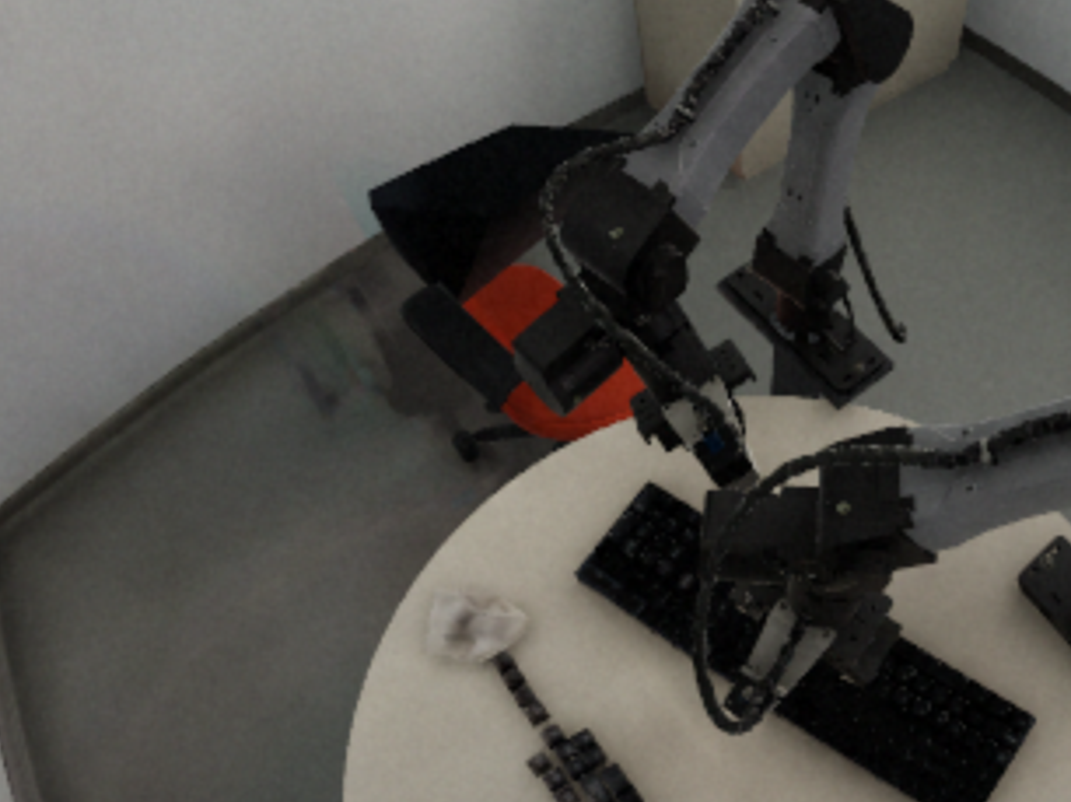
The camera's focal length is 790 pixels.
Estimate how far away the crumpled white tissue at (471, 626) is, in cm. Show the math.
True size: about 9.0 cm
Edge pixels: (430, 619), (521, 636)
Apparent size = sqrt((521 - 430)^2 + (636 - 619)^2) = 93 px
Distance = focal length * true size / apparent size = 790 * 9.0 / 93 = 76.5 cm
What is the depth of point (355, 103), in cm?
167.3
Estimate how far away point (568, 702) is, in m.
0.701
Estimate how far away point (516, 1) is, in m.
1.722
